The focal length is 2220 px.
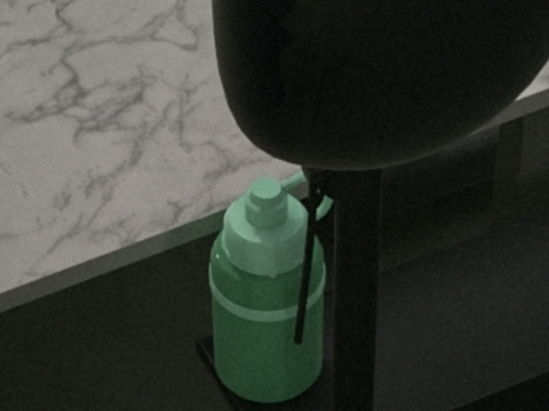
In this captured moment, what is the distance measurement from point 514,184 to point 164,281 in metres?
0.782

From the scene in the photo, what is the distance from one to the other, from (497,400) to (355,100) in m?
0.555

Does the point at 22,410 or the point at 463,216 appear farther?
the point at 463,216

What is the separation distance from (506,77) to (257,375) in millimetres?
570

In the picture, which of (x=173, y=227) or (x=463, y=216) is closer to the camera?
(x=173, y=227)

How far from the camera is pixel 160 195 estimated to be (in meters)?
1.770

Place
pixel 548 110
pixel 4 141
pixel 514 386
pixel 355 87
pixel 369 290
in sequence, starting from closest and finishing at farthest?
pixel 355 87 → pixel 369 290 → pixel 514 386 → pixel 4 141 → pixel 548 110

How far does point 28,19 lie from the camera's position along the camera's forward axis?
1919 millimetres

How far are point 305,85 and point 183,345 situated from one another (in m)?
1.516

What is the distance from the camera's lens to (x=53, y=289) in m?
1.725

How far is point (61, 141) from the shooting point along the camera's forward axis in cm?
181.4

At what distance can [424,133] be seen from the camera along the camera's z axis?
1215 mm

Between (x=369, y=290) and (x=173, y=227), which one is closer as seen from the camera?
(x=369, y=290)

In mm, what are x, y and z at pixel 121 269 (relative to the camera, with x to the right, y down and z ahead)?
(-187, 78, 2719)

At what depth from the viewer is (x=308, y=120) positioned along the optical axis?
116.5 cm

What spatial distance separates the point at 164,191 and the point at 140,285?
93.6 cm

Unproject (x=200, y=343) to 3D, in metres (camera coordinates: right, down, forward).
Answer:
(-0.060, 0.111, 1.792)

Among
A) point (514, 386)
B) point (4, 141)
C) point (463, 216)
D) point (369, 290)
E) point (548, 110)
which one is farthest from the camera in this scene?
point (463, 216)

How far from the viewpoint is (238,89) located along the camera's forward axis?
117.4 cm

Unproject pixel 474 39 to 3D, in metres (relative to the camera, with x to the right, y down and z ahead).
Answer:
(0.104, -0.086, 1.156)

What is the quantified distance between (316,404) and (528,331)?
188 millimetres

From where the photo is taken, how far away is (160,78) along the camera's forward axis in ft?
6.121

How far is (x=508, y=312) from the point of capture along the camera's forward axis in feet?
5.949
